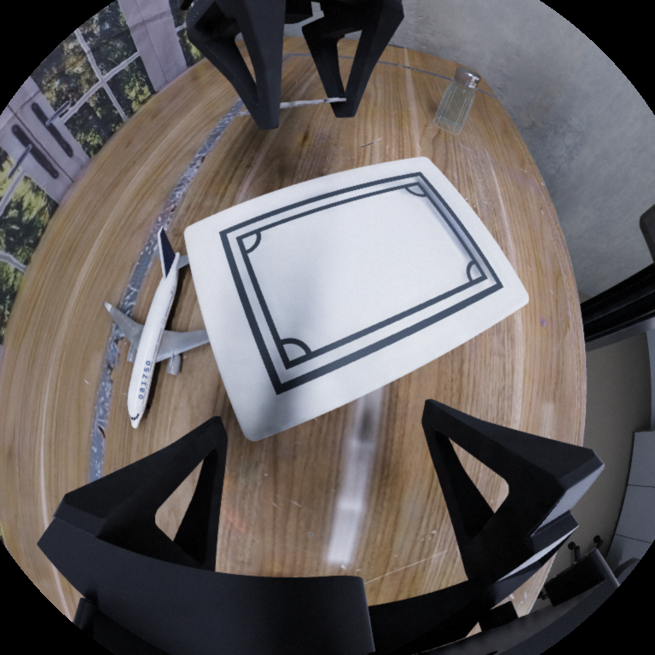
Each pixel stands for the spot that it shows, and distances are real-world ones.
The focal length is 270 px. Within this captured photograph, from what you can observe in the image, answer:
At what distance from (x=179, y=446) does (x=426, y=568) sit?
21.3 centimetres

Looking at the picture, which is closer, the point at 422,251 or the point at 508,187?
the point at 422,251

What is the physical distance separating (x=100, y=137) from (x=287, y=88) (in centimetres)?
34.6

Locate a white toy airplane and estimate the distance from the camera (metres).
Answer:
[157, 347], 0.171 metres

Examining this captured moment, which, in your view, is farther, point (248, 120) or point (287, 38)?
point (287, 38)

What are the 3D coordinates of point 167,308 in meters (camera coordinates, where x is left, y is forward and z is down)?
(0.121, 0.179, -0.015)

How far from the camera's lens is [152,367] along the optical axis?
0.545ft

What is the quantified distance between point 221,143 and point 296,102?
222mm

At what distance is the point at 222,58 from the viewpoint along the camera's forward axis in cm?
7.6

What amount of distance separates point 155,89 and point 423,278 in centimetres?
68.3

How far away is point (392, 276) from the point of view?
12.0cm

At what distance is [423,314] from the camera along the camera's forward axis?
11.5cm

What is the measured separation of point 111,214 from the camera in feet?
0.750

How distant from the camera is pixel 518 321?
0.672 ft

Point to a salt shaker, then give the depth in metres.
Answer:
(462, 99), 0.227 metres

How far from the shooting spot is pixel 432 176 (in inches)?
5.58

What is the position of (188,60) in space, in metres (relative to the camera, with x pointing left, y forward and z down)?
(0.355, 0.373, -0.684)

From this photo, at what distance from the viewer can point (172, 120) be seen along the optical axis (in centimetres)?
28.5

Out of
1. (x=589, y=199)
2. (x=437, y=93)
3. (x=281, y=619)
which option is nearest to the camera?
(x=281, y=619)
